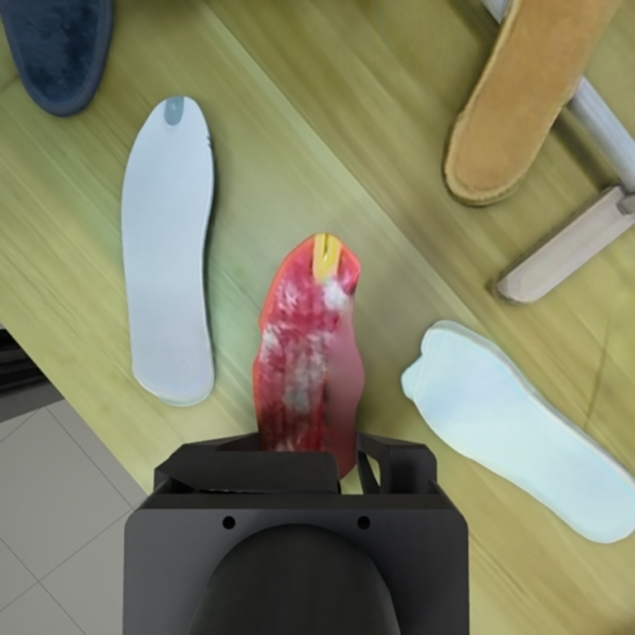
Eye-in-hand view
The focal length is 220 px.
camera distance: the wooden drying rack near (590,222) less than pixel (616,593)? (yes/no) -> Yes.
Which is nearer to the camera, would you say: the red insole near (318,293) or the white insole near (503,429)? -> The red insole.
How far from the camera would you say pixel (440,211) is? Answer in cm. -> 17.2 centimetres.
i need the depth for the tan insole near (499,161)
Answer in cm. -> 15.6 centimetres.
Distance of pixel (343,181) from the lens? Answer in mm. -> 173 millimetres.
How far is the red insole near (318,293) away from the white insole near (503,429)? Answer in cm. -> 18.3 centimetres.
